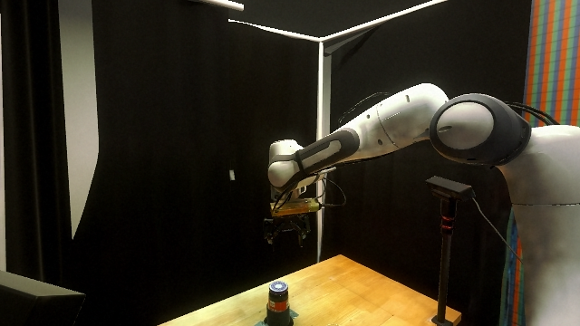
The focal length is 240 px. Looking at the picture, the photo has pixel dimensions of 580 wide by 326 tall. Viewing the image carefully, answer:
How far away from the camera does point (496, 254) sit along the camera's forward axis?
0.97 m

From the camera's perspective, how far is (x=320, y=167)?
21.48 inches

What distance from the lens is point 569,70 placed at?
842 millimetres

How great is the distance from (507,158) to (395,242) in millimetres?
981

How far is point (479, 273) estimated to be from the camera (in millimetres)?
1008

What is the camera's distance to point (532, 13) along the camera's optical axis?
2.977ft

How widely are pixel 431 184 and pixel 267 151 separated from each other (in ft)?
2.65

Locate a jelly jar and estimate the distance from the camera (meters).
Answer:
(275,305), 0.814 meters

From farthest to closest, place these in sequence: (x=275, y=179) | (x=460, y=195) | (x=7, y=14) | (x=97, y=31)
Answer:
1. (x=7, y=14)
2. (x=97, y=31)
3. (x=460, y=195)
4. (x=275, y=179)

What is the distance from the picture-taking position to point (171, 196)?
3.492ft

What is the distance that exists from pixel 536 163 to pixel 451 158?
0.10m

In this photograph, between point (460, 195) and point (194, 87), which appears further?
point (194, 87)

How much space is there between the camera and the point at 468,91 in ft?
3.26

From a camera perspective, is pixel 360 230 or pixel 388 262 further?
pixel 360 230

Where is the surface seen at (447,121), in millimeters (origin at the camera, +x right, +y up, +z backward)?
(235, 62, -366)

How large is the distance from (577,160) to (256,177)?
1166 mm

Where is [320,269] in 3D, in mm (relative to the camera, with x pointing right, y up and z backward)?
(152, -533, -1226)

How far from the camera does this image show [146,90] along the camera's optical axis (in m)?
0.96
